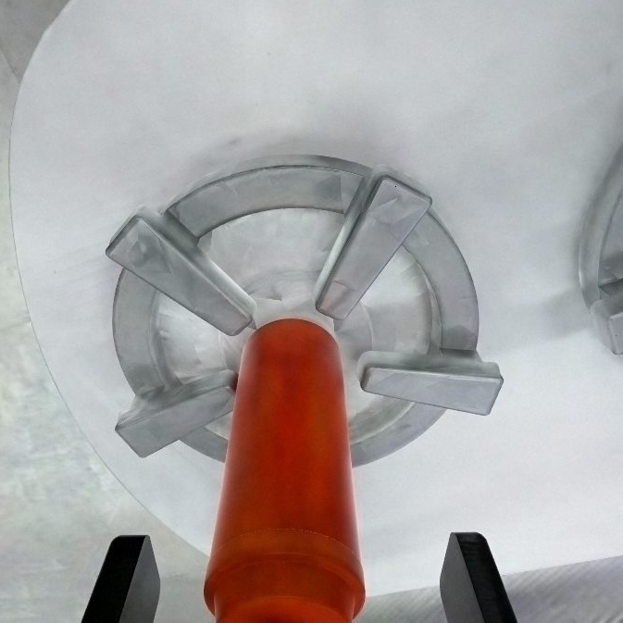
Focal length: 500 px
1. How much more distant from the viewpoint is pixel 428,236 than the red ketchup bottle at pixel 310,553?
6.2 centimeters
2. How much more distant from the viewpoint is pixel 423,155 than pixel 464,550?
5.6 centimeters
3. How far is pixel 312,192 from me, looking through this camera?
15.2 centimeters
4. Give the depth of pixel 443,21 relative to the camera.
14.1 centimeters
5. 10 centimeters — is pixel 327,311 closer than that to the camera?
no
